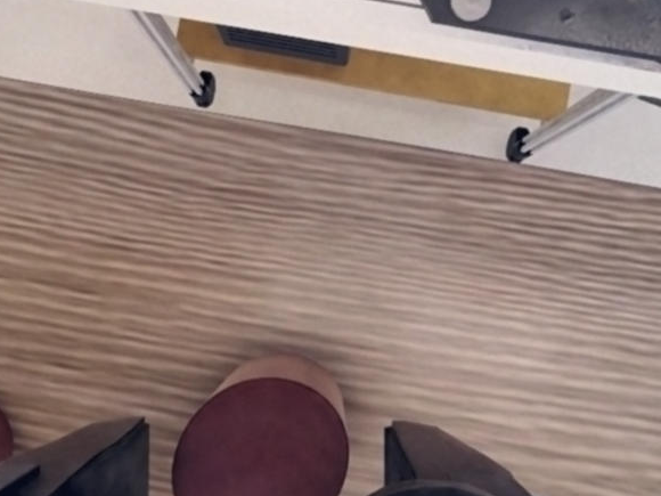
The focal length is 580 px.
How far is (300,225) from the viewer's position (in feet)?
0.556

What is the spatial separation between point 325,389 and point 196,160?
7.8cm

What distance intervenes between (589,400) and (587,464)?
1.8 cm

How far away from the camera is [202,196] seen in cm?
16.9

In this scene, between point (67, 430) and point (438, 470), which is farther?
point (67, 430)

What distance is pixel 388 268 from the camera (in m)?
0.169

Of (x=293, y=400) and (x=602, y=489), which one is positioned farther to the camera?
(x=602, y=489)

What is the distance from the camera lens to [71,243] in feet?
0.553

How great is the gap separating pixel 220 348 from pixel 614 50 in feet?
0.488

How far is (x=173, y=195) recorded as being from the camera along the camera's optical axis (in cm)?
16.9

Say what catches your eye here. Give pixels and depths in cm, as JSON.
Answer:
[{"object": "dark red cylinder", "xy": [233, 456], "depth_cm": 12.7}]

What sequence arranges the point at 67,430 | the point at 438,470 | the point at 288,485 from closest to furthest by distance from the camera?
the point at 438,470 < the point at 288,485 < the point at 67,430

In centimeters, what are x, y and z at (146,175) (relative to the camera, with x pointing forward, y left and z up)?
(17.0, 5.4, 2.2)

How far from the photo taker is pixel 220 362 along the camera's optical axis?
0.168m

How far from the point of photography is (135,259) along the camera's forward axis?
16.9cm

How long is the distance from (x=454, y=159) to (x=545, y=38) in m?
0.047

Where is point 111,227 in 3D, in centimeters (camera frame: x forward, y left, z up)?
(16.9, 6.5, 0.6)

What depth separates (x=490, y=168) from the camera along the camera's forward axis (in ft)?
0.560
